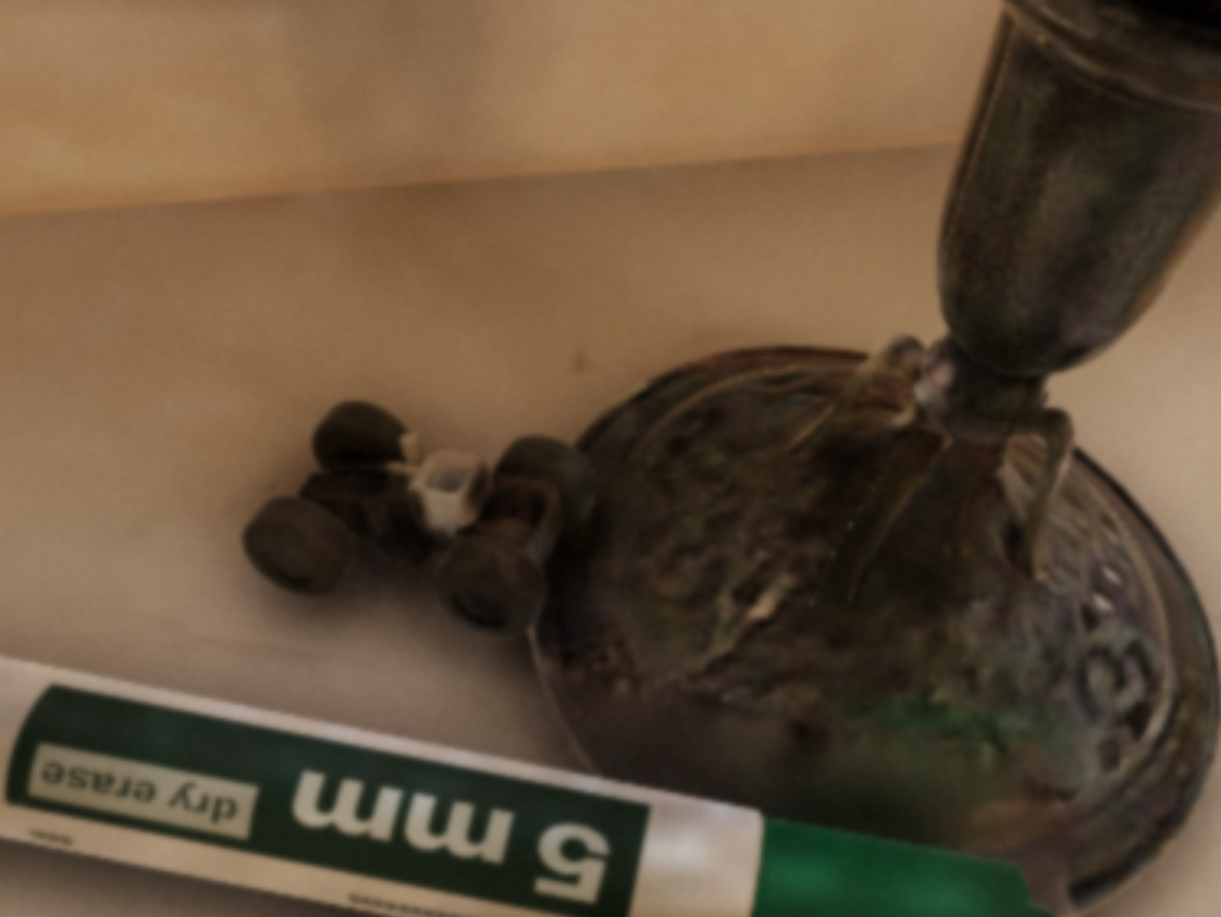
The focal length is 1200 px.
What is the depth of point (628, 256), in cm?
20.2
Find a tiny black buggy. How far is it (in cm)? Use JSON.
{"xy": [514, 523], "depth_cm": 14.2}
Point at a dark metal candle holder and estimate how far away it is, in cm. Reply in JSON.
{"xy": [905, 624], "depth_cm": 13.7}
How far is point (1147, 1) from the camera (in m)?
0.086
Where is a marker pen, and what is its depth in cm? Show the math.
Location: (644, 850)
Edge pixels: (286, 893), (321, 721)
Size in the image = sqrt((321 - 286)**2 + (893 - 721)**2) = 176 px
Physical size ~ 1.7 cm
Distance from the camera = focal length * physical size / size in the image = 1200 * 1.7 / 176 = 11.6 cm
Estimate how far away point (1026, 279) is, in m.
0.105
